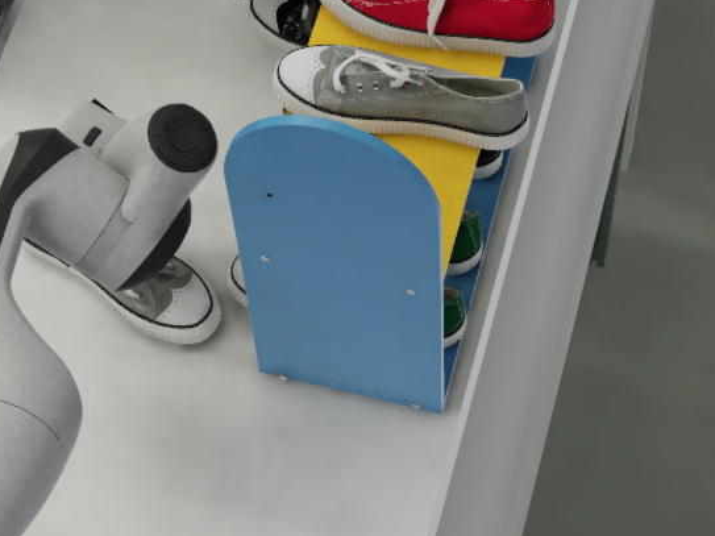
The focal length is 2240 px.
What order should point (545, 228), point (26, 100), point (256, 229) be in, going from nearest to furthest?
1. point (545, 228)
2. point (256, 229)
3. point (26, 100)

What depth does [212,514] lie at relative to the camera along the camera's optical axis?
7.670 feet

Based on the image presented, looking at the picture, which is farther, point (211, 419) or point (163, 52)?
point (163, 52)

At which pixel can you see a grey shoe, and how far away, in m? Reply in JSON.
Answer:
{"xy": [319, 82], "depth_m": 2.194}

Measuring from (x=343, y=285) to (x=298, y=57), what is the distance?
0.758 feet

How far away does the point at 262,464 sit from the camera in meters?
2.362

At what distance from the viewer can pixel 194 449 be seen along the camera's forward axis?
93.37 inches

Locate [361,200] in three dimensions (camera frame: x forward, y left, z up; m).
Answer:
(2.009, -0.004, 0.060)

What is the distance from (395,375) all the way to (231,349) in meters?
0.202

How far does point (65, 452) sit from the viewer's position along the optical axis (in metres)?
1.914

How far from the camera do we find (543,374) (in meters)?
2.114

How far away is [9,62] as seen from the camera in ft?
8.528

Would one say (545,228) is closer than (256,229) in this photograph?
Yes

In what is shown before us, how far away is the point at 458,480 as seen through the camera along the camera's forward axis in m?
1.424

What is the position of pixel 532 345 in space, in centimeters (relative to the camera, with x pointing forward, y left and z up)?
(186.3, -14.5, -6.5)

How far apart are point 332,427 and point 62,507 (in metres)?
0.294

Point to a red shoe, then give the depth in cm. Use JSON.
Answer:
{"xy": [370, 3], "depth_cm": 224.5}

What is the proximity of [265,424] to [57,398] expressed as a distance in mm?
499

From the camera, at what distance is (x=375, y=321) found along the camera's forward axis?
2.227m
